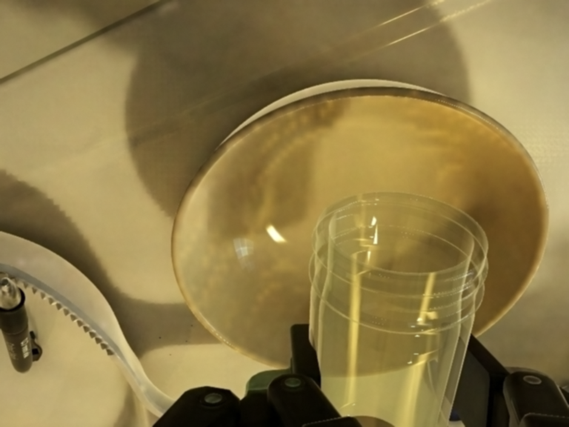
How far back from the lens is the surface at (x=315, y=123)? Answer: 20.7 centimeters
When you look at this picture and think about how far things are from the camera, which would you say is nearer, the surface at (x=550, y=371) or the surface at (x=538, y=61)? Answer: the surface at (x=538, y=61)
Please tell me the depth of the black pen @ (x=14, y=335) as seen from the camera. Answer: 22.2 centimeters
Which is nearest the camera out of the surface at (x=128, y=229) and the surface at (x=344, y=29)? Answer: the surface at (x=344, y=29)
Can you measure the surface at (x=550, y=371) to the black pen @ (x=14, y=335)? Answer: 30.5 centimeters
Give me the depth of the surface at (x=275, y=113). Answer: 15.6 centimeters
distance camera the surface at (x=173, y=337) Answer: 29.5 centimeters
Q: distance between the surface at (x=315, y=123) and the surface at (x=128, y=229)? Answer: 10.8 centimeters
